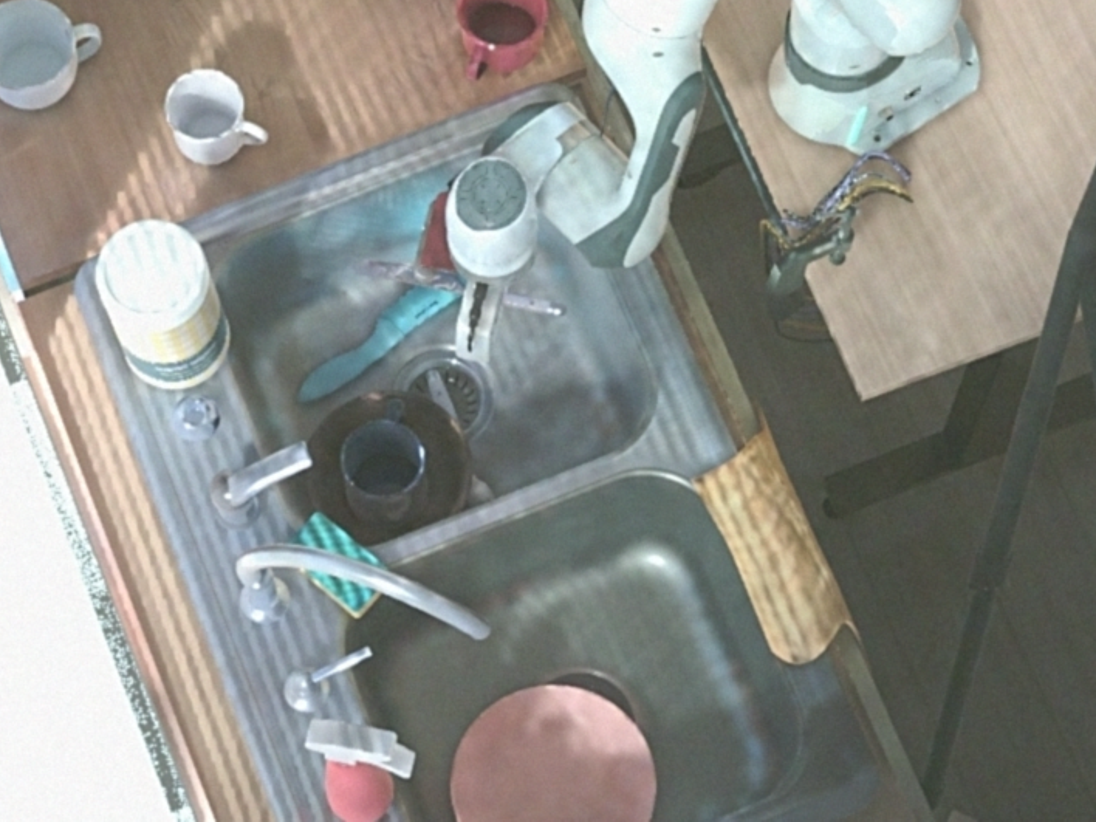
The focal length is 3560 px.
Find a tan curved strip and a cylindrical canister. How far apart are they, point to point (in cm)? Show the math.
Tan curved strip: at (787, 558), depth ~ 349.8 cm
Cylindrical canister: at (169, 294), depth ~ 343.5 cm
Difference in the image plane ~ 65.7 cm
Depth difference = 349.8 - 343.5 = 6.3 cm
Straight-line distance = sqrt(difference in the image plane**2 + depth difference**2) = sqrt(65.7**2 + 6.3**2) = 66.0 cm
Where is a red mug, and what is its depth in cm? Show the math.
Location: (499, 10)
Edges: (461, 28), (547, 14)
Size in pixels = sqrt((547 - 461)**2 + (28 - 14)**2) = 87 px
Actual size ~ 9.0 cm
Depth = focal length * actual size / size in pixels = 3560 * 9.0 / 87 = 368.3 cm
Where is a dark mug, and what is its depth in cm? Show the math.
Location: (381, 476)
Edges: (344, 473), (423, 457)
Size in pixels = sqrt((423 - 344)**2 + (473 - 457)**2) = 81 px
Actual size ~ 8.4 cm
Depth = focal length * actual size / size in pixels = 3560 * 8.4 / 81 = 369.2 cm
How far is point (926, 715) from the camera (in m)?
4.389
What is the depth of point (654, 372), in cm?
358.4
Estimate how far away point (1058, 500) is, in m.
4.471
